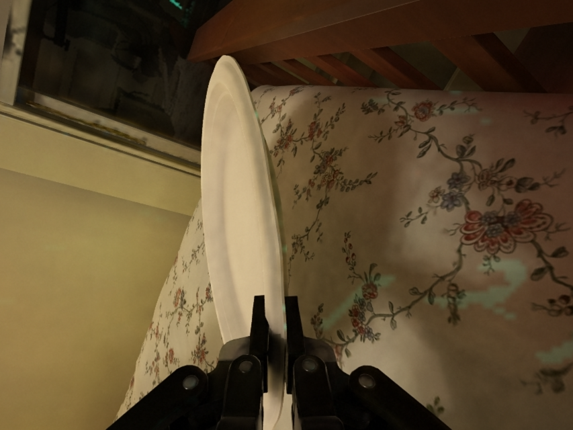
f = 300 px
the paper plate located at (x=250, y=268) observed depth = 236 millimetres
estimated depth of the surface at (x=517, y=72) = 233 millimetres
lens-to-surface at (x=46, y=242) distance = 733 millimetres
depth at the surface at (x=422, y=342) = 198 millimetres
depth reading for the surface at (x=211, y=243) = 334 millimetres
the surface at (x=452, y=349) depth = 183 millimetres
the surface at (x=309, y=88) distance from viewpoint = 422 millimetres
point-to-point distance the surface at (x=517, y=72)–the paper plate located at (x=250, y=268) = 247 millimetres
